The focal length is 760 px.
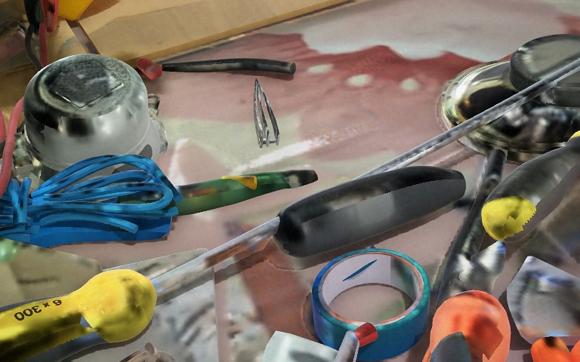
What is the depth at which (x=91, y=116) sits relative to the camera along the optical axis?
1.260ft

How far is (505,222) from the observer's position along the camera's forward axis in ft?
1.020

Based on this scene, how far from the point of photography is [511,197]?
1.030ft

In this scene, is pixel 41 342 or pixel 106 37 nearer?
pixel 41 342

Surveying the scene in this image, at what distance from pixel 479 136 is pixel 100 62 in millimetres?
208

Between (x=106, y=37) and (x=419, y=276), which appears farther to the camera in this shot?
(x=106, y=37)

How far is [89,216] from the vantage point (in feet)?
1.194

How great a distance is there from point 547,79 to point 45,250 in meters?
0.261

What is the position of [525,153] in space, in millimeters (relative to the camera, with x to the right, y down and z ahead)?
(121, -14, 392)

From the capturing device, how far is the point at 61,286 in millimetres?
331

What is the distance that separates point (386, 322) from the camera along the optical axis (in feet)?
0.960

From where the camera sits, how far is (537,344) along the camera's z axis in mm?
287

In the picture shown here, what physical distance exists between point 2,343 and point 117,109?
14.5cm

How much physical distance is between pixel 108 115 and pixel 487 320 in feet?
0.718

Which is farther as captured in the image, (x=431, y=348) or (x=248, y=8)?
(x=248, y=8)

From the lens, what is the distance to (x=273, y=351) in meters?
0.280

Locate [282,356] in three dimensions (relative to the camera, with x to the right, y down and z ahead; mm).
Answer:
(-3, 64, 279)
